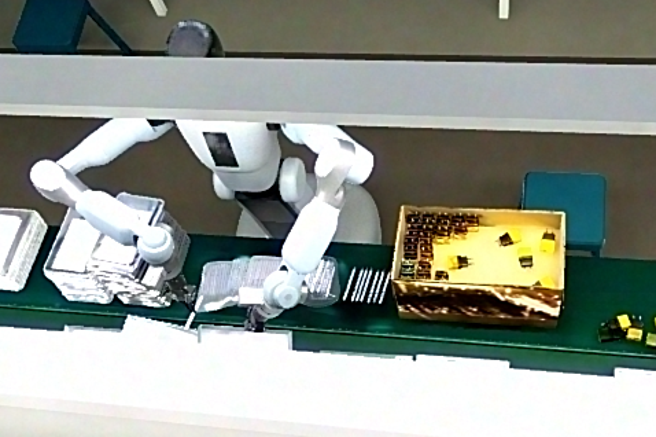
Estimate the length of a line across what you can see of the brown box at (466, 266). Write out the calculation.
Real span ~ 48.0 cm
Endpoints: (392, 263), (563, 270)
Apparent span = sqrt((563 - 392)**2 + (270 - 263)**2) = 171 px
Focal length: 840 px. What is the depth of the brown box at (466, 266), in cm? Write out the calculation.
Distance from the camera = focal length * real span / apparent span = 840 * 48.0 / 171 = 235.8 cm
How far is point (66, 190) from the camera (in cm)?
227.4
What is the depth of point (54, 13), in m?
3.633
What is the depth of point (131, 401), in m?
1.948
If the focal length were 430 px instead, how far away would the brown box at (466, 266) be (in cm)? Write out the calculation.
Distance from the camera = focal length * real span / apparent span = 430 * 48.0 / 171 = 120.7 cm
